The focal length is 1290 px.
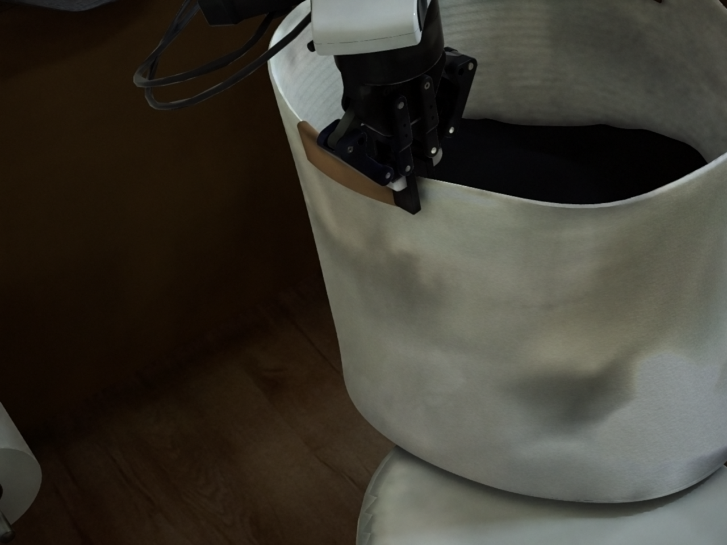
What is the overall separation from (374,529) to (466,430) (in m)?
0.125

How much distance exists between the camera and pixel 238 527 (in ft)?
5.491

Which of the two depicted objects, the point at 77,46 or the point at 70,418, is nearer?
the point at 77,46

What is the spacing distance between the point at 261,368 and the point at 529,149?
27.94 inches

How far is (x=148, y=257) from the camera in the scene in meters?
1.632

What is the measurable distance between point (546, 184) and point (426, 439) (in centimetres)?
25.4

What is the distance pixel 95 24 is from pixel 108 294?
391 mm

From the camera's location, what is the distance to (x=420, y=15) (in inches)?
29.59

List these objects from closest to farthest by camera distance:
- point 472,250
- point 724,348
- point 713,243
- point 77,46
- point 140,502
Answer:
point 472,250
point 713,243
point 724,348
point 77,46
point 140,502

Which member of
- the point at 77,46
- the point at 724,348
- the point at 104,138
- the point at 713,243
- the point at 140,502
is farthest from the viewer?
the point at 140,502

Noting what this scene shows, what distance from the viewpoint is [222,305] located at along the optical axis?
177.4 centimetres

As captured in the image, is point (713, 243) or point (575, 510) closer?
point (713, 243)

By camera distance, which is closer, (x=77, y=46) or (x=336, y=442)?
(x=77, y=46)

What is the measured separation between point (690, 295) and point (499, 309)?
0.162 m

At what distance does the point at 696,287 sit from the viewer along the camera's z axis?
3.409 ft

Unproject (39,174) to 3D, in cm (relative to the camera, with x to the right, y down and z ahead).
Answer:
(-36.5, -11.0, 145.1)

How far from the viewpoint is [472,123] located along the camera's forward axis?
1.300 meters

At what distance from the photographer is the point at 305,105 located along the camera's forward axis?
1.172 metres

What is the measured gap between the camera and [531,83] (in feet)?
4.237

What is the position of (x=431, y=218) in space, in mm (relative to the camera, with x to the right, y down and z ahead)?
(51, -40, 952)

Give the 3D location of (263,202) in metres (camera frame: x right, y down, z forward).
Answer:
(-0.131, -0.092, 1.696)

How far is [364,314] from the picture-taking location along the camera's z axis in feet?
3.629

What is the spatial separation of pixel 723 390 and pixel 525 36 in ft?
1.291
